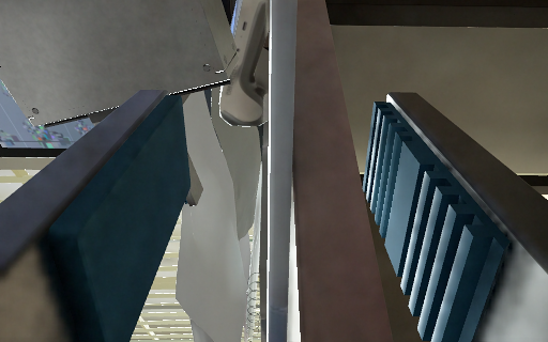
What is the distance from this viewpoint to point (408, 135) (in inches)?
2.43

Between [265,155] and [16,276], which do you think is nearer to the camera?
[16,276]

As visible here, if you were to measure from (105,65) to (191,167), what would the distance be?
0.327ft

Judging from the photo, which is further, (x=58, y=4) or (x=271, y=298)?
(x=58, y=4)

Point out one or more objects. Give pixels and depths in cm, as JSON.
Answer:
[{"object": "flat rectangular slab", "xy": [280, 19], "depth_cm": 11.8}]

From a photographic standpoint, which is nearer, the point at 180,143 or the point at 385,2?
the point at 180,143

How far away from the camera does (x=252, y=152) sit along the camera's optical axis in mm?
561

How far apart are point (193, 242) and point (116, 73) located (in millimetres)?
144

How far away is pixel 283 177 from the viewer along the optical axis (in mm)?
135

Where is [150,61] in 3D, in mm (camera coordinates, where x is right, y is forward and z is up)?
(-74, 231, 65)

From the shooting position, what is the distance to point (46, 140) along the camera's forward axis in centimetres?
69.5

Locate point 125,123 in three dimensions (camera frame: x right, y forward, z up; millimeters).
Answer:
(-23, 61, 8)

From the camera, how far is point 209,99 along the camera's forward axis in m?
0.630

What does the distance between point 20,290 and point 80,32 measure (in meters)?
0.231

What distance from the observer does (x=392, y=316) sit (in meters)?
0.610

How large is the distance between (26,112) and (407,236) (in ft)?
0.912

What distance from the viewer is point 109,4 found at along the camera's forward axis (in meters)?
0.215

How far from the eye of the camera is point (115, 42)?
227 mm
